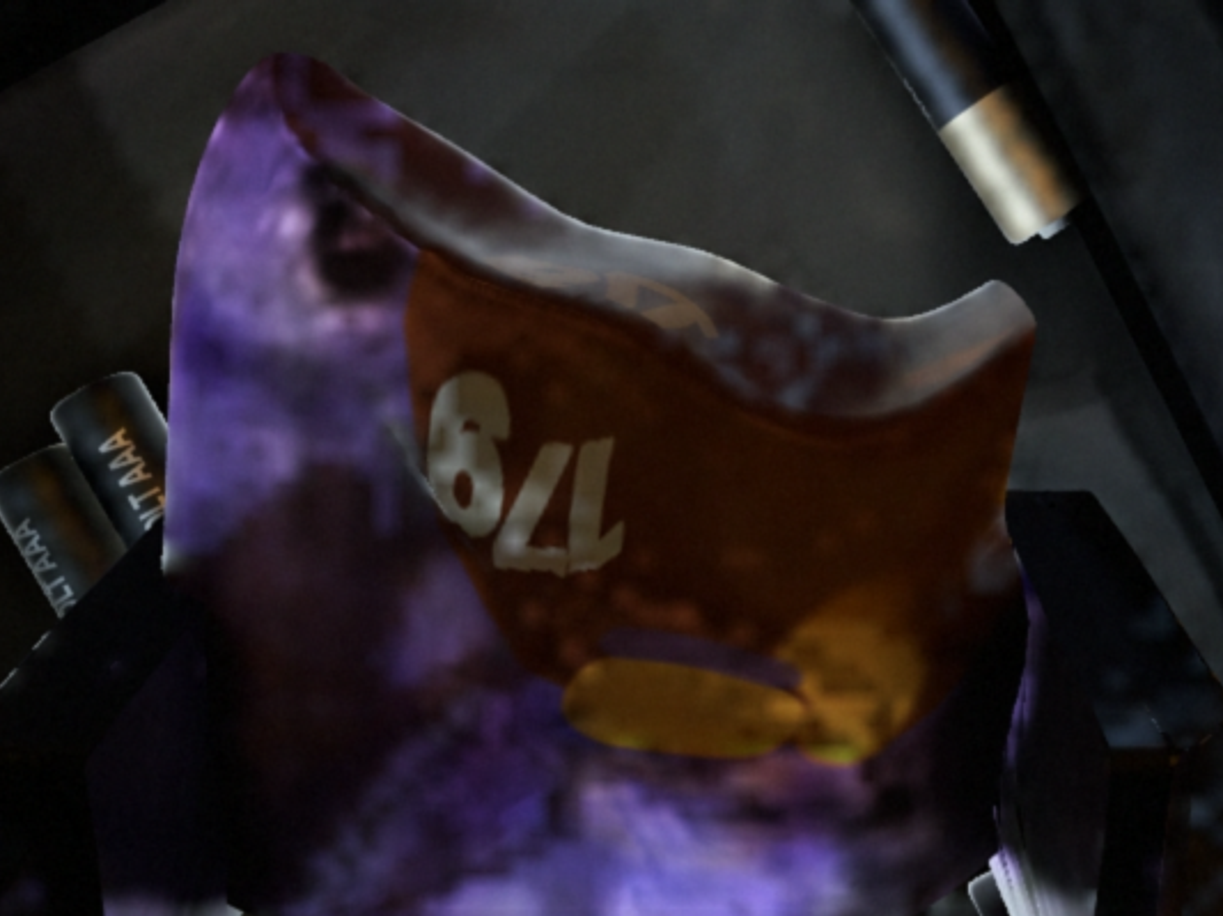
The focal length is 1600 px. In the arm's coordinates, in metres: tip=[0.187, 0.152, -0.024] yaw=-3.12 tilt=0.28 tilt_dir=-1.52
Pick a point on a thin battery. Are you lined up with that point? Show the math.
Thin battery: at (946, 65)
Going straight down, the gripper lands at: (675, 523)
Gap right in the picture ≈ 0.029 m
Gap up in the picture ≈ 0.048 m
Picture right, in the arm's axes = (cos(yaw), sin(yaw)) = (cos(-3.12), sin(-3.12)) = (-1.000, -0.022)
Picture up, in the arm's axes = (-sin(yaw), cos(yaw)) = (0.022, -1.000)
Move = gap right × picture right + gap up × picture up = 0.029 × (-1.000, -0.022) + 0.048 × (0.022, -1.000) = (-0.028, -0.049) m
New position = tip + move = (0.187, 0.152) + (-0.028, -0.049) = (0.159, 0.103) m
Length of the move = √((-0.028)² + (-0.049)²) = 0.056 m
Lined up (within 0.02 m)? 0.056 ≥ 0.02, so no
